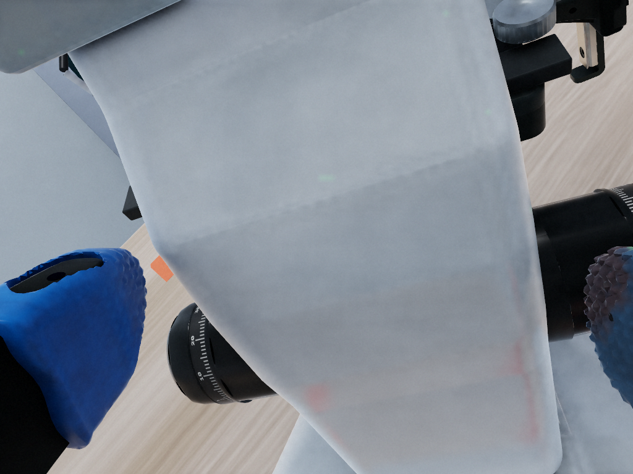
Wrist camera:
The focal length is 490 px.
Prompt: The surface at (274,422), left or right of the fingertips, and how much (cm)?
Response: Left 3.7 cm.

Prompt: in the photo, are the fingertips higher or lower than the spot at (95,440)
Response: Higher.

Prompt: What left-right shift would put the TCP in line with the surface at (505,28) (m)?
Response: Right 0.046 m.

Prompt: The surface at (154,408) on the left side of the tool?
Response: Yes.

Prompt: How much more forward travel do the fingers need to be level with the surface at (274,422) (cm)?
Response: 9.7 cm.

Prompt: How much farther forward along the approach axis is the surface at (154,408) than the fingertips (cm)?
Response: 12.6 cm.

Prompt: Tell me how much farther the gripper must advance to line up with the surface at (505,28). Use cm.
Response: 7.9 cm.

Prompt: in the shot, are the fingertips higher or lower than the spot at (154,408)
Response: Higher.

